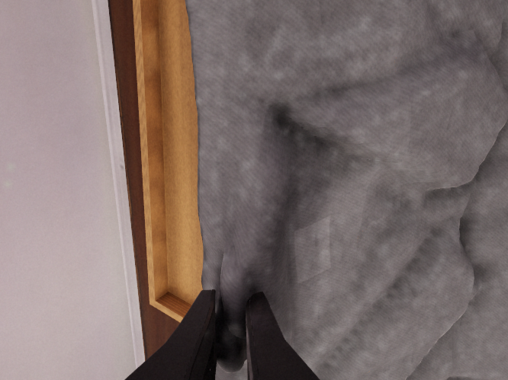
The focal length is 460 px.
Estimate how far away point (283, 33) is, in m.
0.124
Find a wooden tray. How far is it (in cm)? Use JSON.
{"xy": [155, 176], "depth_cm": 38.6}
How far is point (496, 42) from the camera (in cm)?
16.9
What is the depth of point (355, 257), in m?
0.186
